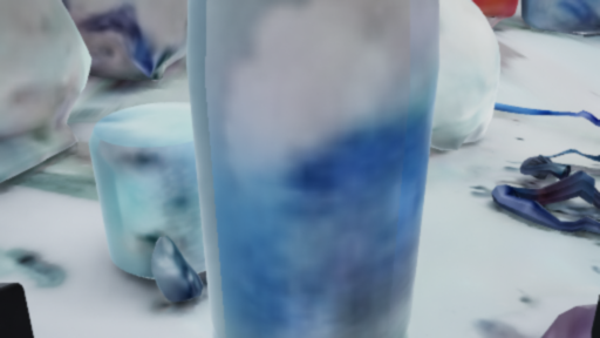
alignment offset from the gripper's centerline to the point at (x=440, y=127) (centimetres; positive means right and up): (10, -5)
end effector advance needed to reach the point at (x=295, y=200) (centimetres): 5
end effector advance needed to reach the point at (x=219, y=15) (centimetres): 5
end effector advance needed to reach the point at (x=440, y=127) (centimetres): 30
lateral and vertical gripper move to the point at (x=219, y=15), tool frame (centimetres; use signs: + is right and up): (-2, 4)
